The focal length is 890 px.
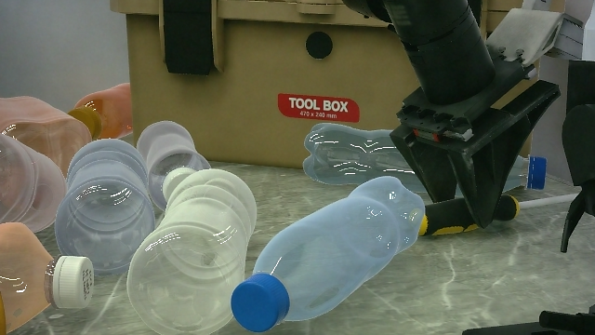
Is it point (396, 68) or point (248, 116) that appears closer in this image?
point (396, 68)

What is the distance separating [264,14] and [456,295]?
0.378m

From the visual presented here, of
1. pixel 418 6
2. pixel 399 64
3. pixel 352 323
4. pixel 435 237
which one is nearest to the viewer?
pixel 352 323

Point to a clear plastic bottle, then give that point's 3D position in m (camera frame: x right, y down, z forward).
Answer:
[220,222], at (-0.046, 0.033, 0.535)

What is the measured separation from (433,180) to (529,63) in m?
0.123

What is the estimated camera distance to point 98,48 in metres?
1.097

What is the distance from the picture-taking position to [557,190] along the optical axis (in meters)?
0.873

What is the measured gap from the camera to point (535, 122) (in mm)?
681

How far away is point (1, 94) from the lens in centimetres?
106.5

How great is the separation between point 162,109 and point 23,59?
9.44 inches

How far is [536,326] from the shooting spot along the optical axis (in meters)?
0.473

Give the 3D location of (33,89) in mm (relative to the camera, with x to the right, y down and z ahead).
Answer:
(-319, -94, 1076)

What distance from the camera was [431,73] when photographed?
666 mm

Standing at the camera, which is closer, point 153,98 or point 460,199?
point 460,199

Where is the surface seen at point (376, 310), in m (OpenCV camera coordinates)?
(0.050, 0.090, 0.564)

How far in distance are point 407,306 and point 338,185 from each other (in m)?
0.303

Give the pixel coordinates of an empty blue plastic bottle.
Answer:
(317, 260)

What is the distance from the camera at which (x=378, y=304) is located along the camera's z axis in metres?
0.573

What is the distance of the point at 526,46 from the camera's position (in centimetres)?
69.3
